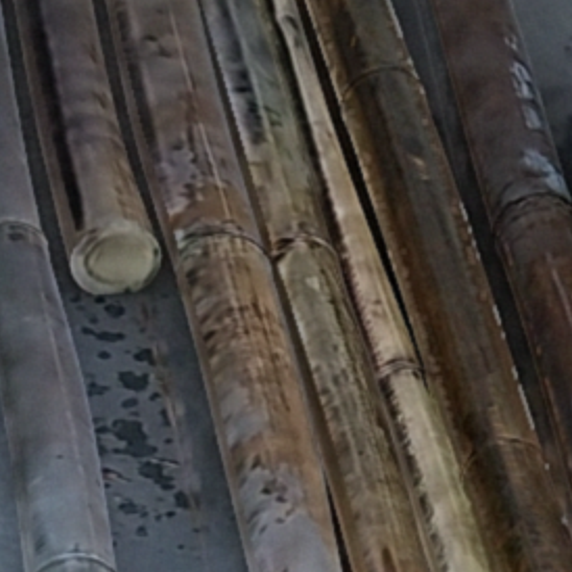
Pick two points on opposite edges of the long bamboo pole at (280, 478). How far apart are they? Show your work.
True size ≈ 7.8 cm
Edge pixels: (229, 492), (321, 467)
Size in pixels = √((321 − 229)² + (492 − 467)²) = 95 px
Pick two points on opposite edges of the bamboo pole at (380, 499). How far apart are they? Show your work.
True size ≈ 6.2 cm
Edge pixels: (336, 512), (408, 491)
Size in pixels = √((408 − 336)² + (512 − 491)²) = 75 px
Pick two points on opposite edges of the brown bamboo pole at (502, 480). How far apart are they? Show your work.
True size ≈ 7.4 cm
Edge pixels: (463, 494), (548, 464)
Size in pixels = √((548 − 463)² + (494 − 464)²) = 90 px
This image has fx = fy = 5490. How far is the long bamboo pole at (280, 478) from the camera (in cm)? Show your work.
Depth = focal length × true size ÷ size in pixels = 5490 × 7.8 ÷ 95 = 450.8 cm
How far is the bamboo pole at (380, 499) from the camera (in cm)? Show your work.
Depth = focal length × true size ÷ size in pixels = 5490 × 6.2 ÷ 75 = 453.8 cm
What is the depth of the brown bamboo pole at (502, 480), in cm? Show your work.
Depth = focal length × true size ÷ size in pixels = 5490 × 7.4 ÷ 90 = 451.4 cm
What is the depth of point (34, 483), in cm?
451.0
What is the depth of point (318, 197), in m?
4.863
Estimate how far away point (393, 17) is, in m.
5.016
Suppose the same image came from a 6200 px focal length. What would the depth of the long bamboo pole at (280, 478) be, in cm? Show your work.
Depth = focal length × true size ÷ size in pixels = 6200 × 7.8 ÷ 95 = 509.1 cm
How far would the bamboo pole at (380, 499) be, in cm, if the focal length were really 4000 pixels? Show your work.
Depth = focal length × true size ÷ size in pixels = 4000 × 6.2 ÷ 75 = 330.7 cm
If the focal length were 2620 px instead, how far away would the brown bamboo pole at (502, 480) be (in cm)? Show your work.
Depth = focal length × true size ÷ size in pixels = 2620 × 7.4 ÷ 90 = 215.4 cm
